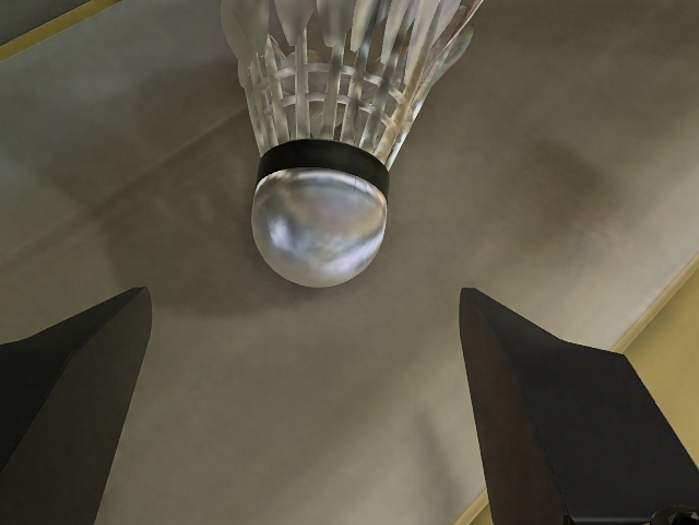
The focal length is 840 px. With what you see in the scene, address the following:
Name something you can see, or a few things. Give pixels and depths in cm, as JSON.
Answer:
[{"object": "white shuttlecock", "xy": [336, 198], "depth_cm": 15.9}]

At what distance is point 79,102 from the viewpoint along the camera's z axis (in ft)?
0.706

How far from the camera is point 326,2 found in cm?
16.5

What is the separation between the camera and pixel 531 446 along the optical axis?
73mm

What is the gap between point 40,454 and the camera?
0.248ft

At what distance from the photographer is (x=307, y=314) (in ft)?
0.568

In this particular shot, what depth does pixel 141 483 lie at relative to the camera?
14.9cm

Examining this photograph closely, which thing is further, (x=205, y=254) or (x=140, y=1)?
(x=140, y=1)

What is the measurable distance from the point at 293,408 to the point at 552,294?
0.060 m

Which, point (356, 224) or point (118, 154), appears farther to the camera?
point (118, 154)

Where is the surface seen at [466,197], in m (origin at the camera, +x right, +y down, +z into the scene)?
(0.027, -0.015, 0.195)

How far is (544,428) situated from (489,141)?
0.466 ft

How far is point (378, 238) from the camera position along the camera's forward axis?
166 mm

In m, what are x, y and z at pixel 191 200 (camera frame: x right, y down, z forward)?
(-0.036, -0.014, 0.193)

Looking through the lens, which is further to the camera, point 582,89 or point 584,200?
point 582,89

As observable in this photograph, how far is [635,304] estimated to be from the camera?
0.576ft

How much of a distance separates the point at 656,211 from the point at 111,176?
5.00 inches

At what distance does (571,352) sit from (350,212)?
7.8 centimetres
